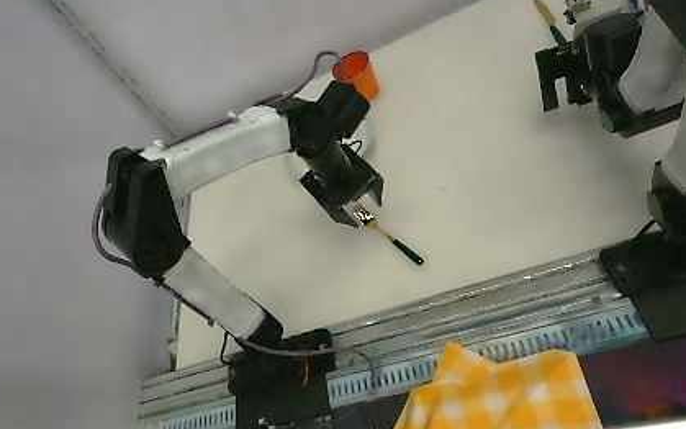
### Which is farther out, the surface at column 194, row 293 or the surface at column 441, row 92?
The surface at column 441, row 92

### I'm trying to tell which is farther from the camera, the surface at column 218, row 7 or the surface at column 482, row 230.
The surface at column 218, row 7

### Report the depth value at the surface at column 328, row 97. Report lengths in cm. Round it.
68 centimeters

### The surface at column 441, row 92 from the surface at column 166, row 331, distance, in cm? Round it.
80 centimeters

### What distance is the surface at column 95, row 72 from the camera at, in cm? Round it.
111 centimeters

### Estimate the true distance between the surface at column 95, row 72 and the surface at column 194, row 293. Report lengths in cm. Round it.
80 centimeters

